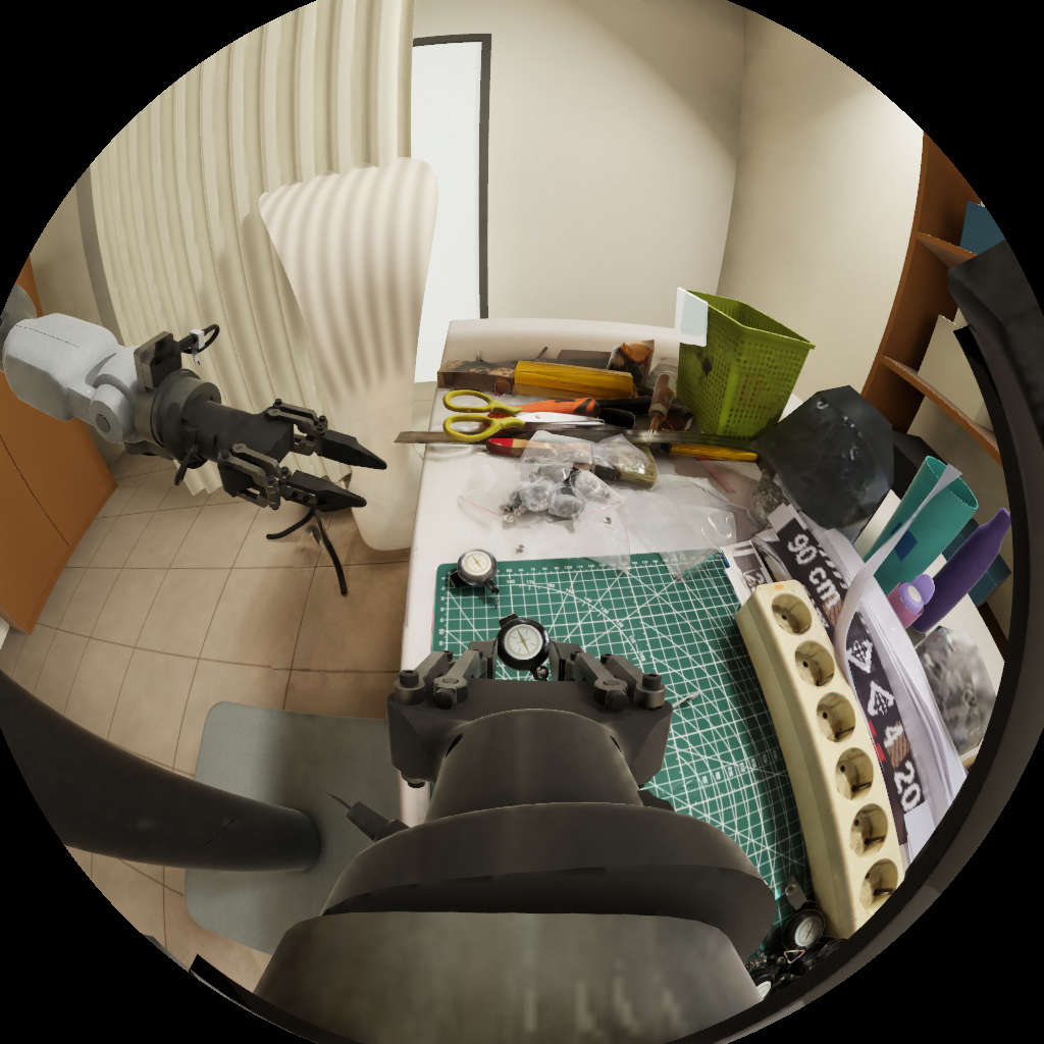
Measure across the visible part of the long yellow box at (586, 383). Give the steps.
Physical size ≈ 16.7 cm
Edges: (514, 376), (633, 388)
Apparent size = sqrt((633 - 514)^2 + (388 - 376)^2) = 120 px
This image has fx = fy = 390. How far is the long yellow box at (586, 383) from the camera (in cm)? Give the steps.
Depth = focal length * physical size / apparent size = 390 * 16.7 / 120 = 54.3 cm
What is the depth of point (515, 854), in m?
0.029
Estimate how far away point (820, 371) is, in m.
1.283
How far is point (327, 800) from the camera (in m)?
0.533
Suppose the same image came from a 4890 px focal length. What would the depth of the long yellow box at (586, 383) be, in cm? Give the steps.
Depth = focal length * physical size / apparent size = 4890 * 16.7 / 120 = 680.5 cm
